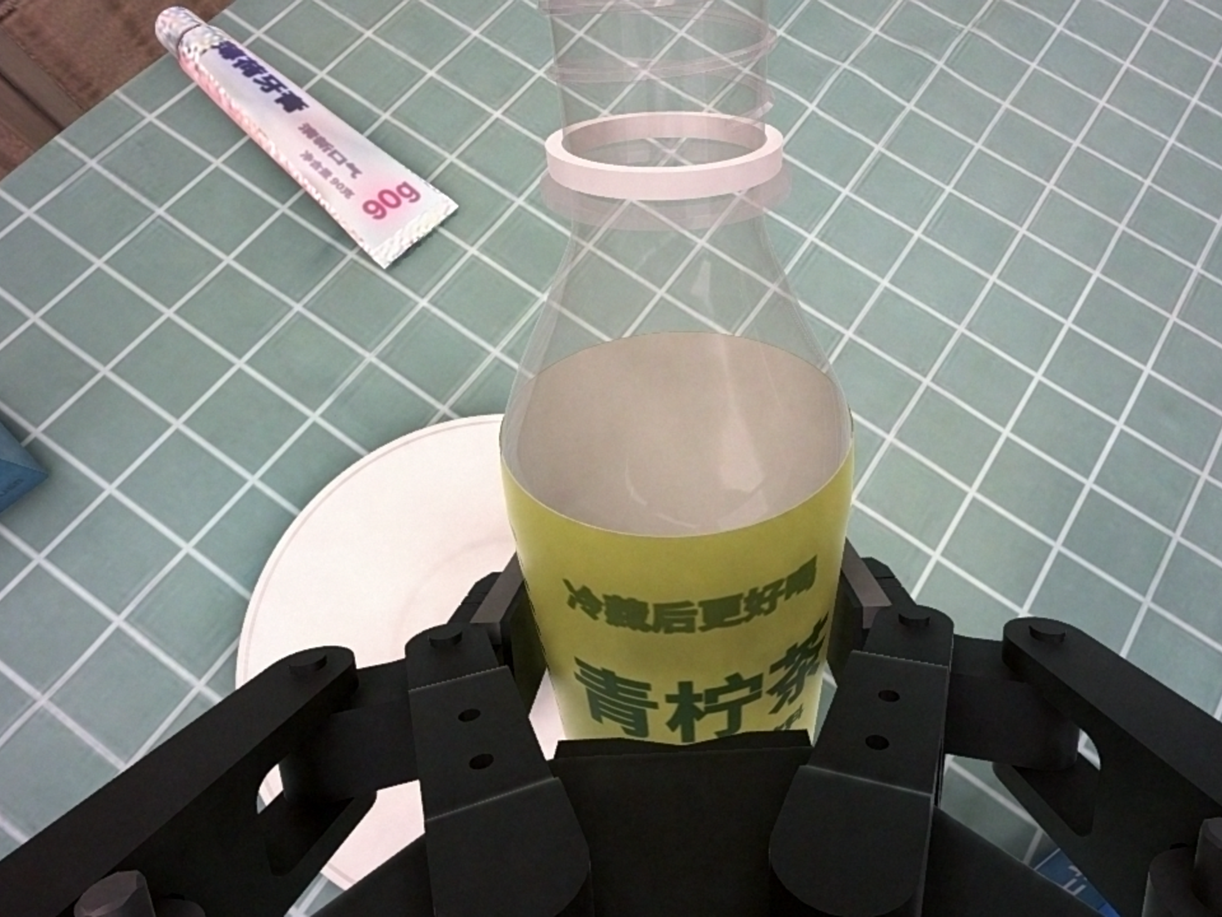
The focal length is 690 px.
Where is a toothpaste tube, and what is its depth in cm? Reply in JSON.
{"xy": [381, 226], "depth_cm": 35.7}
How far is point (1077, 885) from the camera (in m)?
0.26
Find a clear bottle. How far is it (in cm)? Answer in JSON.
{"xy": [643, 420], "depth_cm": 8.7}
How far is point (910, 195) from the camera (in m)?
0.39
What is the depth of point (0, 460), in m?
0.29
